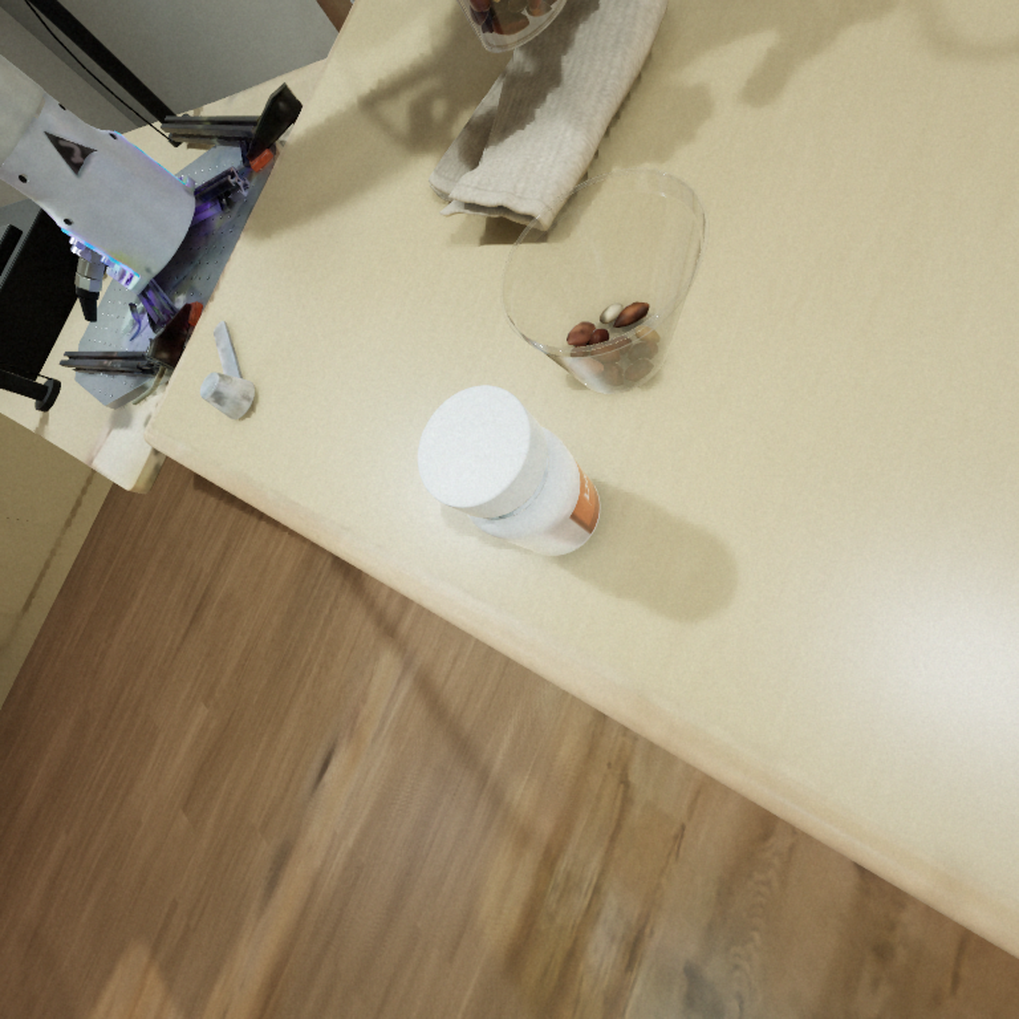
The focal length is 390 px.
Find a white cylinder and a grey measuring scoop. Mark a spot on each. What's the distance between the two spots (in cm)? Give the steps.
White cylinder: at (486, 462), depth ≈ 12.7 cm
Grey measuring scoop: at (227, 401), depth ≈ 35.6 cm
Gap across the image ≈ 26.4 cm
Depth gap = 35.6 - 12.7 = 22.9 cm
Straight-line distance = √(gap across the image² + depth gap²) = √(26.4² + 22.9²) = 34.9 cm
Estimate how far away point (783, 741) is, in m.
0.154
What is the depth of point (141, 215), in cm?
49.6
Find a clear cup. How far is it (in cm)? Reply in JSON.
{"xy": [630, 252], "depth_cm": 19.8}
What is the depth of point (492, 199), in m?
0.252
